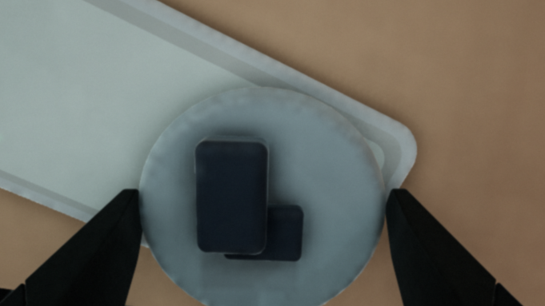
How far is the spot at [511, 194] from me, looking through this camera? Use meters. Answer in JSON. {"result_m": 0.131}
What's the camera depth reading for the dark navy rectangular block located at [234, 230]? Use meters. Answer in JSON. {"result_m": 0.083}
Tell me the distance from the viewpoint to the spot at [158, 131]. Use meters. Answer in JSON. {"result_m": 0.115}
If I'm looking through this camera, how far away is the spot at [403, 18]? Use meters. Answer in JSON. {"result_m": 0.115}
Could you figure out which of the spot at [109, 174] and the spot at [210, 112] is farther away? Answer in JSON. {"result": "spot at [109, 174]"}
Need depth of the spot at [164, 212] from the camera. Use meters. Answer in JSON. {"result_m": 0.095}
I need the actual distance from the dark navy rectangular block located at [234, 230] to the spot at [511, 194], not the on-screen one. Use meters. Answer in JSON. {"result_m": 0.115}
